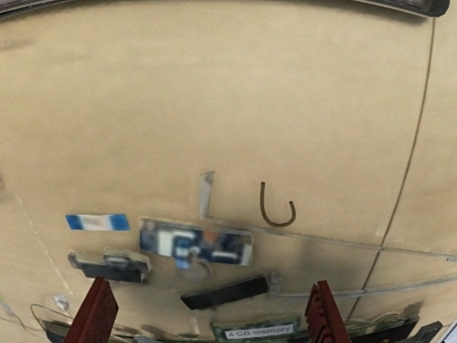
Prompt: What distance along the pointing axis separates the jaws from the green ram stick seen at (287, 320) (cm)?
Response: Looks like 4.3cm.

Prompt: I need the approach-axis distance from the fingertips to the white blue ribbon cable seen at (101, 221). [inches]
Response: That'd be 1.8in.

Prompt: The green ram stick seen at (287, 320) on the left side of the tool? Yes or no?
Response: no

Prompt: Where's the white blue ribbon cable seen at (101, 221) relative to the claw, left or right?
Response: Left, judging by the image.

